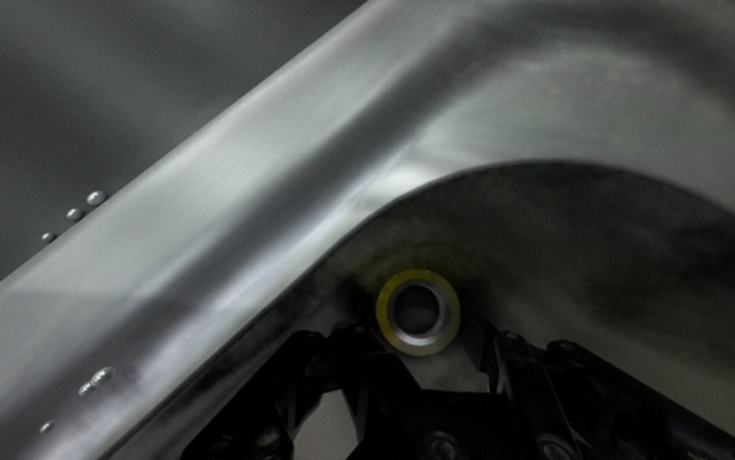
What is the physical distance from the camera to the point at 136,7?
5.5 cm

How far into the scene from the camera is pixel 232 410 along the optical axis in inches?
2.85

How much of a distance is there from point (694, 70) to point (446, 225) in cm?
6.4

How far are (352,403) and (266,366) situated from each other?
3.7 cm

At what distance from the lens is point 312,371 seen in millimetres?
104

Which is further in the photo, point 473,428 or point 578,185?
point 473,428

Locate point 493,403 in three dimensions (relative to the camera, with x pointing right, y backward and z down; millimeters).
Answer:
(38, -85, 52)

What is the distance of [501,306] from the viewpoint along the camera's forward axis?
15.5 centimetres

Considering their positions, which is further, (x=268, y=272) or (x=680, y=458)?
(x=680, y=458)

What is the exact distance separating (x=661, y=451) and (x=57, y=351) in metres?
0.13

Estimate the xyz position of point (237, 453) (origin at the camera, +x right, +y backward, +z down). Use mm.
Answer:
(-28, -62, 48)

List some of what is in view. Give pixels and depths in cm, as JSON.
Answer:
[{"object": "yellow tape roll", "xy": [436, 335], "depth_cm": 15.2}]

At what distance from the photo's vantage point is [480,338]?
128 mm

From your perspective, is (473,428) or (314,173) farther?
(473,428)

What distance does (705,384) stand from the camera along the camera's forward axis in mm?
82

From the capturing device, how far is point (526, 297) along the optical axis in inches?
5.45

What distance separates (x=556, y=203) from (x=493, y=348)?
0.255ft

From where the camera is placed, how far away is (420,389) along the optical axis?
7.8cm
